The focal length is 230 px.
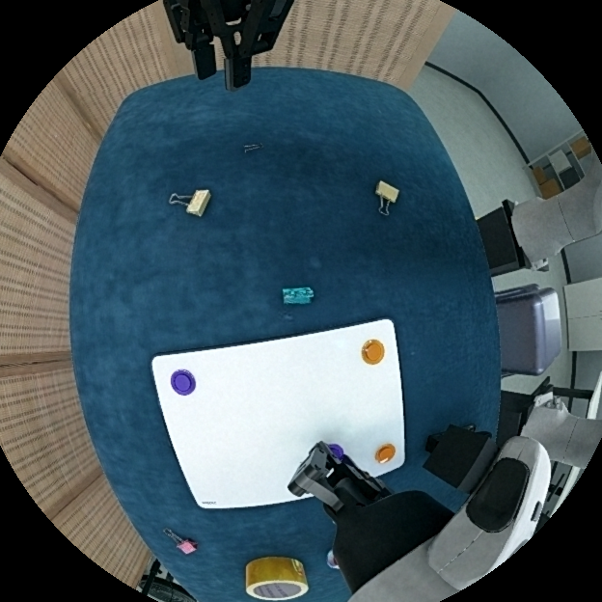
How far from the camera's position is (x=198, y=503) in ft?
0.652

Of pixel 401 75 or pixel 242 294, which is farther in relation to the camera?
pixel 401 75

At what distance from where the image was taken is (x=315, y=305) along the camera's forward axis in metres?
0.263

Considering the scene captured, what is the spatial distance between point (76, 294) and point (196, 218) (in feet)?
0.692

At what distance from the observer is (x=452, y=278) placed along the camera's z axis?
304 mm

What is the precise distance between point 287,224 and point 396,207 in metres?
0.168

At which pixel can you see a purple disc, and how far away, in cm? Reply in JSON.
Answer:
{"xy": [177, 382], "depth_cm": 21.5}

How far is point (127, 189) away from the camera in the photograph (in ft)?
0.789

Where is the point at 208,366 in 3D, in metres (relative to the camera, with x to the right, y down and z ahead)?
(-0.101, 0.071, 0.230)

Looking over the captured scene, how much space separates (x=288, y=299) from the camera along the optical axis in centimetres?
24.9

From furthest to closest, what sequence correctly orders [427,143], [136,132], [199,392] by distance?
[427,143] > [136,132] > [199,392]

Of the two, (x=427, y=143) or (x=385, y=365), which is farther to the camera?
(x=427, y=143)

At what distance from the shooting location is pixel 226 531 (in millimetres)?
201

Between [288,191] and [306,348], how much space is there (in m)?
0.199

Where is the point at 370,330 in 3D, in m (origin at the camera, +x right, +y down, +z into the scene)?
(0.084, 0.035, 0.264)

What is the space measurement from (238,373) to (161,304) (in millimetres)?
122

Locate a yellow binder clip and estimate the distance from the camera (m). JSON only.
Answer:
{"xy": [196, 204], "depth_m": 0.243}

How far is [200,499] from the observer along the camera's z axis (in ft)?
0.657

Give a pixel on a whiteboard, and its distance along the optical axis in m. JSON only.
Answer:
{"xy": [289, 408], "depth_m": 0.238}

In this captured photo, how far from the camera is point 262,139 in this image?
0.283 m

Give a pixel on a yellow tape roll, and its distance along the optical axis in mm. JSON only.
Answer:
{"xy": [288, 560], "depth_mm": 198}

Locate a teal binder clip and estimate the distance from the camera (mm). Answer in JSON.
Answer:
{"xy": [288, 296], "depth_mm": 242}

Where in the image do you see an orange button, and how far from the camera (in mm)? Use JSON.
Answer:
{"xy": [375, 348], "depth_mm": 256}
